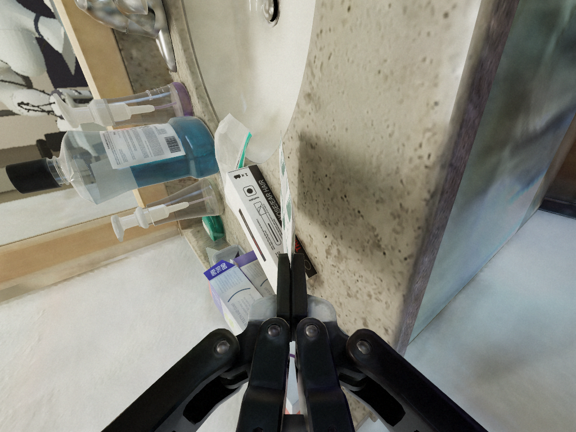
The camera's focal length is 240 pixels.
Q: Not the pixel distance, the real one: how far is the tablet strip at 287,199 from the surface at 143,414? Reply in plain English.
A: Roughly 94 millimeters.
Q: the camera and the blue mouthwash bottle at 91,158 less than 200 millimeters apart? Yes or no?
A: no
Q: What's the range from the camera to the tablet strip at 287,199? Reply in plain English.
A: Its depth is about 122 millimeters.
Q: If I drew a straight line from the blue mouthwash bottle at 91,158 to the clear soap pump bottle at 130,112, how long would it be? Reply in plain English.
A: 130 millimeters
Q: Work out whether the surface at 179,26 or the surface at 567,186 is the more distant one. Reply in plain English.
A: It's the surface at 567,186.
Q: What's the distance from my viewpoint to the clear soap pump bottle at 130,112? Reply in plain English.
A: 408 millimeters or so.
Q: distance from camera to the surface at 143,414? Reply in plain English.
A: The surface at 143,414 sits about 69 millimeters away.
Q: Estimate how far from the lens the surface at 364,33 is. Reply in plain English.
A: Roughly 138 millimeters.
